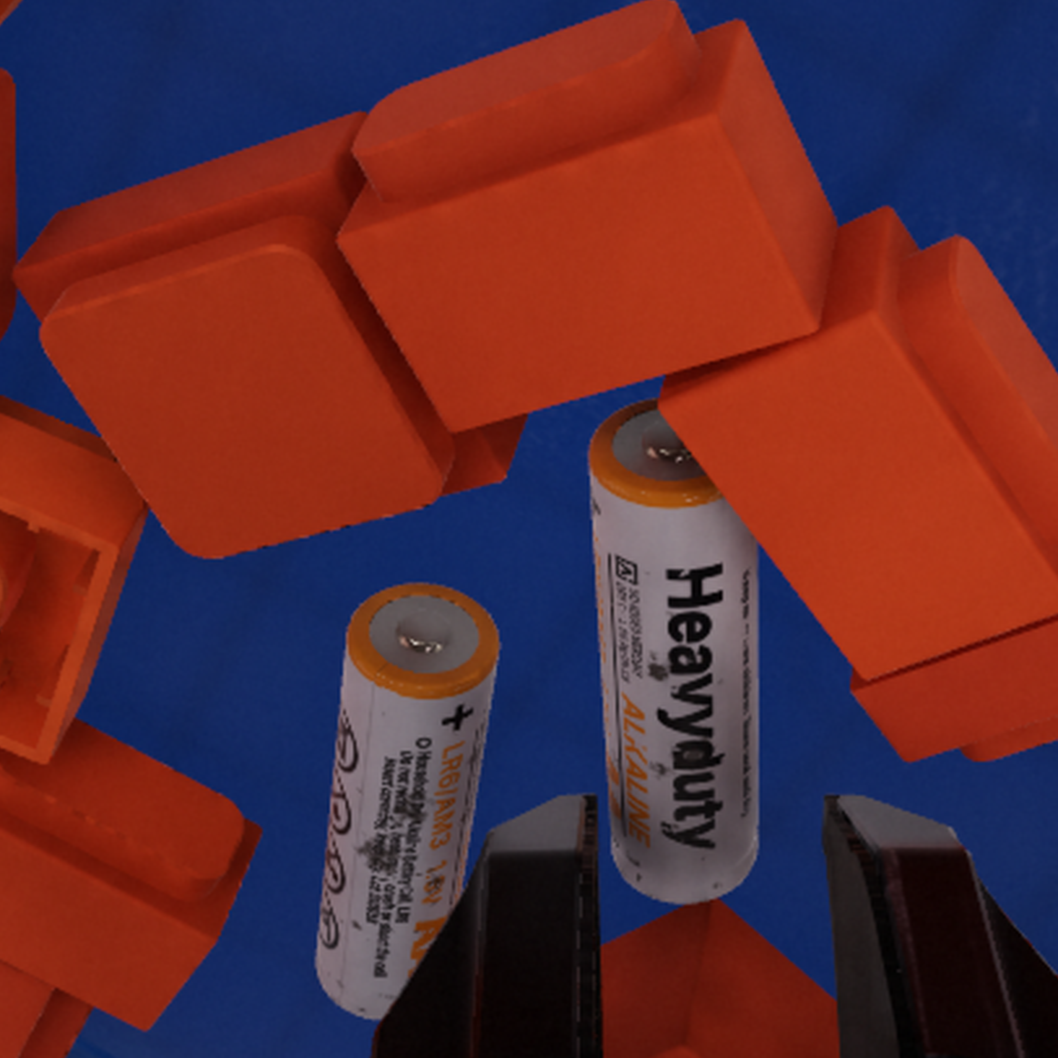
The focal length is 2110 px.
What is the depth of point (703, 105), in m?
0.146
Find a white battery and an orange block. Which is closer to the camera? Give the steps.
White battery: pixel (708, 700), depth ≈ 18.0 cm
Orange block: pixel (536, 250), depth ≈ 15.3 cm
Compare the depths: 15.3 < 18.0
Closer to the camera: orange block
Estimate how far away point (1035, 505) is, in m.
0.161
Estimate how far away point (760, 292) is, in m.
0.152
